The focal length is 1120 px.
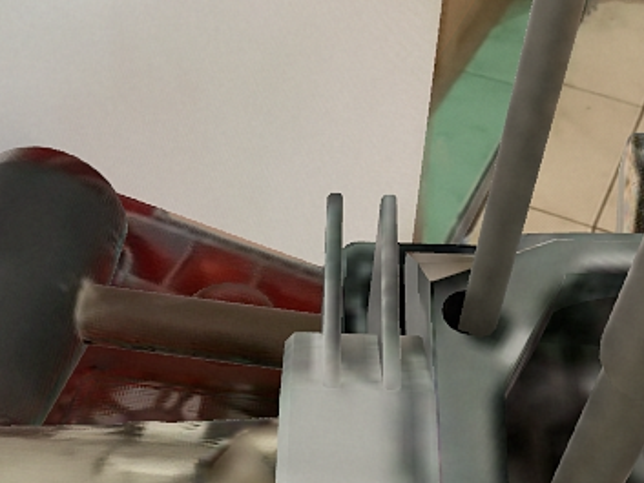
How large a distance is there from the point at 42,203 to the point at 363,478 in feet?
0.847

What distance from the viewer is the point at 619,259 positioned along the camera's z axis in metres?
0.174

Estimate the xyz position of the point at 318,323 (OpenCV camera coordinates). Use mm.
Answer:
(-1, 28, 376)

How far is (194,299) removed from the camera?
382 mm

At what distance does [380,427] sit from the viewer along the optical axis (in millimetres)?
155

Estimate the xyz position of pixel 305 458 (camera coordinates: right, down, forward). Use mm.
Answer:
(-2, 30, 151)

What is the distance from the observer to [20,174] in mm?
392

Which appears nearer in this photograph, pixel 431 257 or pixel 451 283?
pixel 451 283

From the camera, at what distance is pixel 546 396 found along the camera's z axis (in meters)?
0.177

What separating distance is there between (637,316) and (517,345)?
9.2 centimetres

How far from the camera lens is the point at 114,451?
270mm

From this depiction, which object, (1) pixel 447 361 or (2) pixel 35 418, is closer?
(1) pixel 447 361

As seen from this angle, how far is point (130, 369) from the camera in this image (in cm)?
41.4

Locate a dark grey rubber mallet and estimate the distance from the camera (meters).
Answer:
[4,290], 0.355 meters

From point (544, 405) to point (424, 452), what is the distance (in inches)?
1.24

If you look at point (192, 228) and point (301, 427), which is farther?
point (192, 228)

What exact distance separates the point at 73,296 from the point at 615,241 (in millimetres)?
236

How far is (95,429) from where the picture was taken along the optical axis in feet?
0.926
